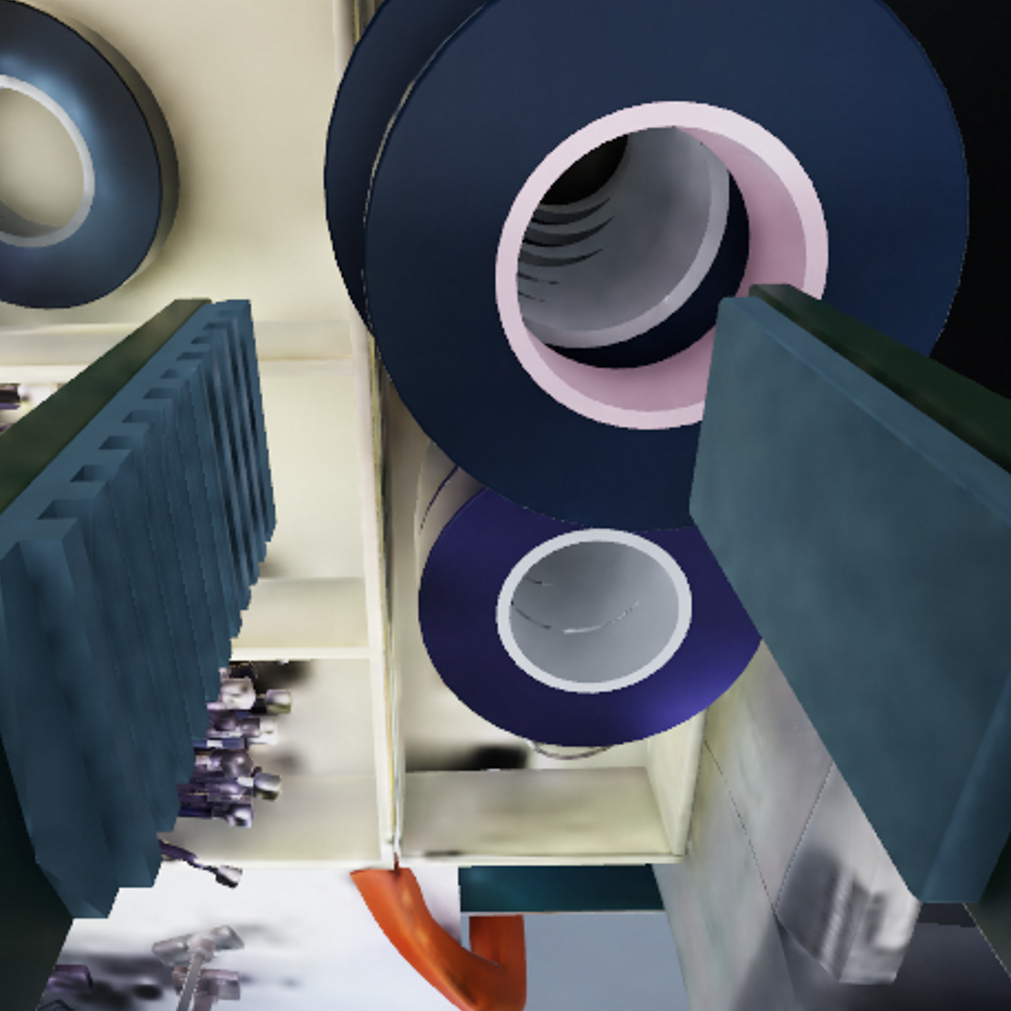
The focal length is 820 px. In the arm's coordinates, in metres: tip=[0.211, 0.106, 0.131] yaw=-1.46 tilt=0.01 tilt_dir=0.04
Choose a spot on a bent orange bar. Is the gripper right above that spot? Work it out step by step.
Bent orange bar: at (426, 946)
Where the gripper would land: (463, 318)
Offset right in the image ~ -0.013 m
Offset up in the image ~ -0.303 m
Image right, in the arm's axes = (cos(yaw), sin(yaw)) = (cos(-1.46), sin(-1.46)) = (0.111, -0.994)
Image up, in the arm's axes = (-sin(yaw), cos(yaw)) = (0.994, 0.111)
Move = offset right * image right + offset up * image up = -0.013 * (0.111, -0.994) + (-0.303) * (0.994, 0.111) = (-0.303, -0.021) m
Target = tip + move = (0.211, 0.106) + (-0.303, -0.021) = (-0.092, 0.085) m
Distance to move = sqrt((-0.303)**2 + (-0.021)**2) = 0.304 m
Lined up (within 0.02 m)? 0.304 >= 0.02, so no
